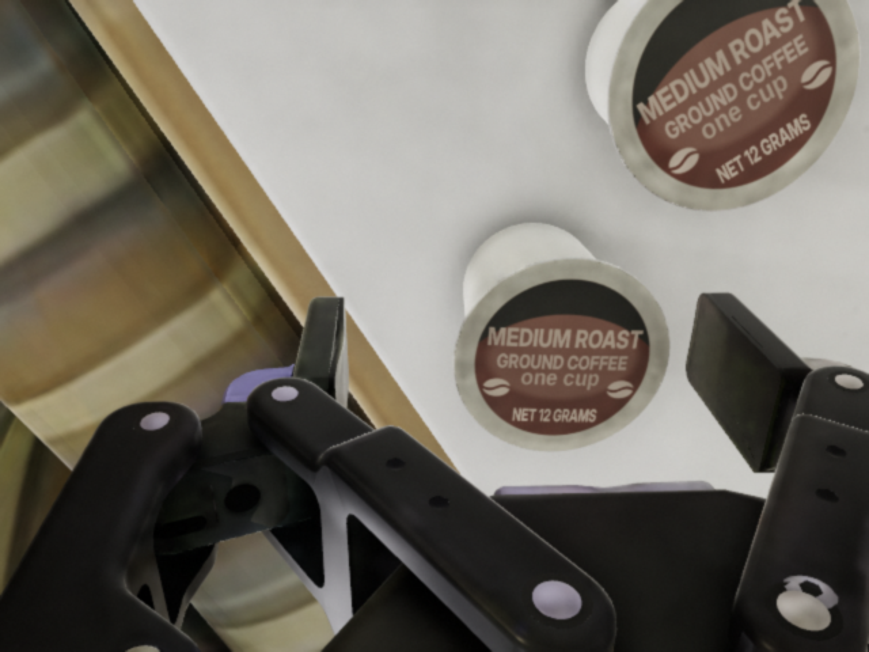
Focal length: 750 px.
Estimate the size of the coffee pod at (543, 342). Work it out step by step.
True size ≈ 5.3 cm
Edge pixels: (463, 290), (644, 408)
Apparent size = sqrt((644 - 463)^2 + (408 - 290)^2) = 216 px
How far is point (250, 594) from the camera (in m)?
0.318
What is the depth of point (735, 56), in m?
0.142
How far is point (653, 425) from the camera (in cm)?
23.4
